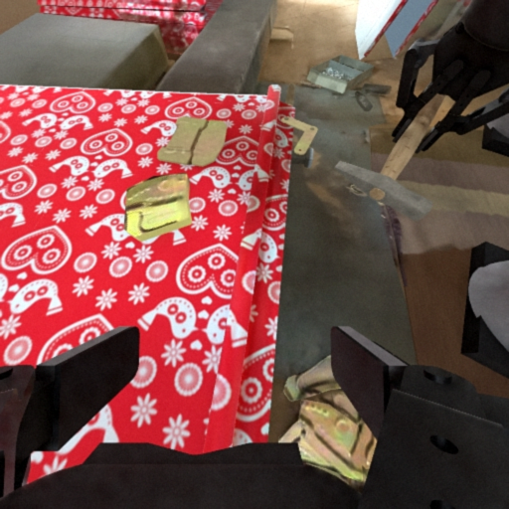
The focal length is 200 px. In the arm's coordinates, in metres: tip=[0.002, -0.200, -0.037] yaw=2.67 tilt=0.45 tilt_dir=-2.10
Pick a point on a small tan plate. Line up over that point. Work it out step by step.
Small tan plate: at (188, 139)
Where the gripper would land: (240, 349)
Gap right in the picture ≈ -0.068 m
Gap up in the picture ≈ 0.227 m
Picture right, in the arm's axes = (cos(yaw), sin(yaw)) = (cos(2.67), sin(2.67)) = (-0.891, 0.454)
Picture up, in the arm's axes = (-sin(yaw), cos(yaw)) = (-0.454, -0.891)
Move = gap right · picture right + gap up · picture up = -0.068 · (-0.891, 0.454) + 0.227 · (-0.454, -0.891) = (-0.042, -0.233) m
New position = tip + move = (0.002, -0.200) + (-0.042, -0.233) = (-0.040, -0.433) m
Distance to move = √((-0.042)² + (-0.233)²) = 0.237 m
Lined up to begin with (within 0.02 m)? 0.237 ≥ 0.02, so no
